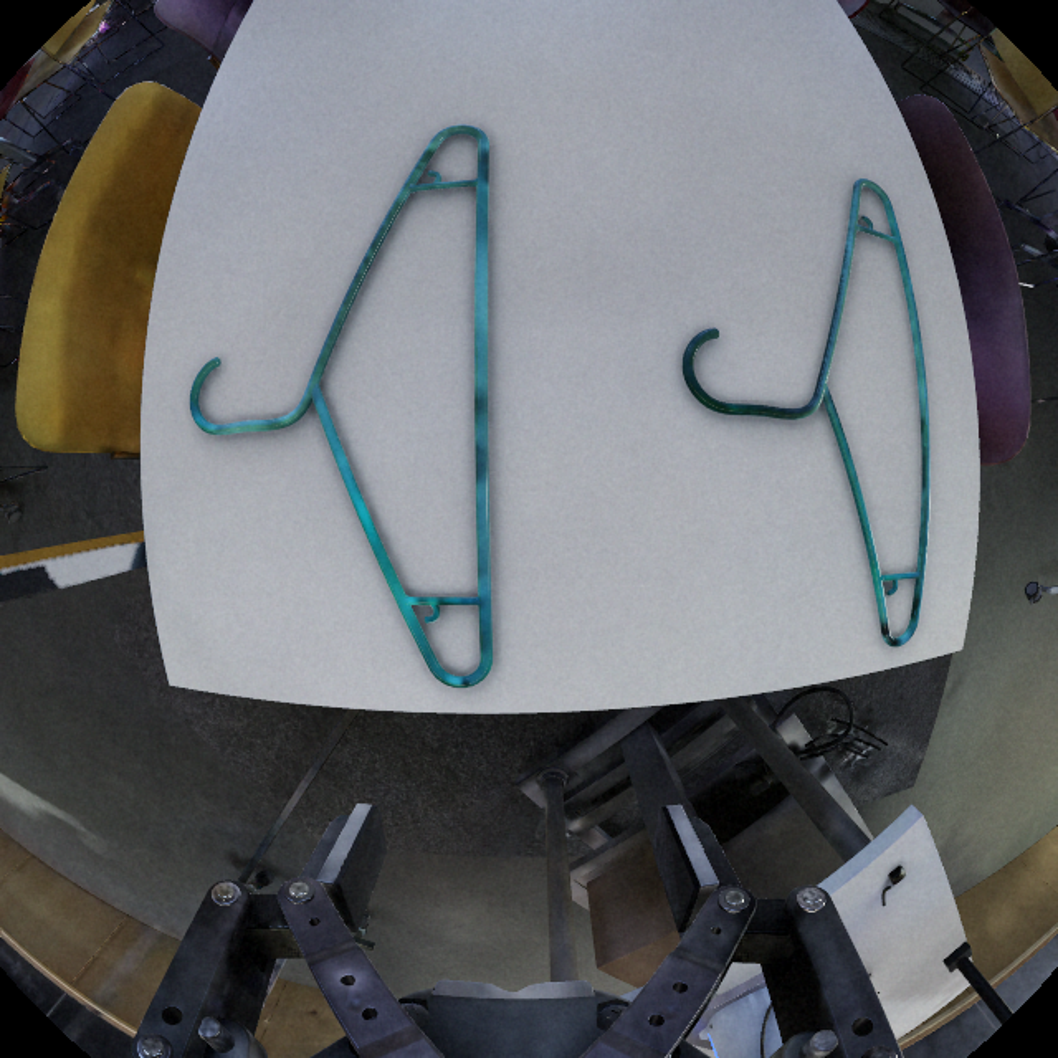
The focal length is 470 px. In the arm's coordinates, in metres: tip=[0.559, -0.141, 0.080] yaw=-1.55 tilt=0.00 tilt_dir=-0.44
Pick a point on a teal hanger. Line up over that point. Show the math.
Teal hanger: at (483, 554)
Spot straight below the gripper: (524, 637)
Gap right in the image ≈ -0.026 m
Gap up in the image ≈ 0.058 m
Image right, in the arm's axes = (cos(yaw), sin(yaw)) = (cos(-1.55), sin(-1.55)) = (0.021, -1.000)
Image up, in the arm's axes = (-sin(yaw), cos(yaw)) = (1.000, 0.021)
Move = gap right · image right + gap up · image up = -0.026 · (0.021, -1.000) + 0.058 · (1.000, 0.021) = (0.057, 0.027) m
New position = tip + move = (0.559, -0.141) + (0.057, 0.027) = (0.616, -0.114) m
Distance to move = √(0.057² + 0.027²) = 0.063 m
Lined up already (within 0.02 m)? 0.063 ≥ 0.02, so no
